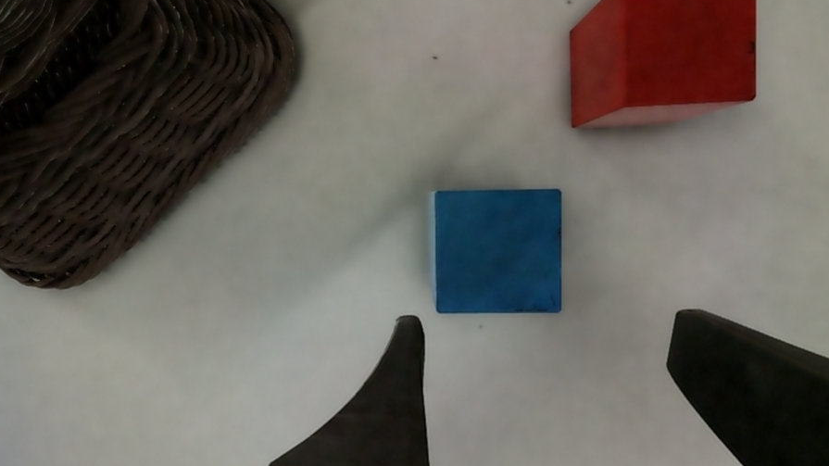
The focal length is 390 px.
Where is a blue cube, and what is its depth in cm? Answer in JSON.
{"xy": [490, 258], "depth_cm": 15.5}
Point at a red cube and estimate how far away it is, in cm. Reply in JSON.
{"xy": [628, 74], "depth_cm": 15.1}
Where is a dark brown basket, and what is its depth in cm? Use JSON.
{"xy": [54, 144], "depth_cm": 14.5}
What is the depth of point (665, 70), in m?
0.150
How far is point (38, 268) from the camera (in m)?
0.193
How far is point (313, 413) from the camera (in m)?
0.213
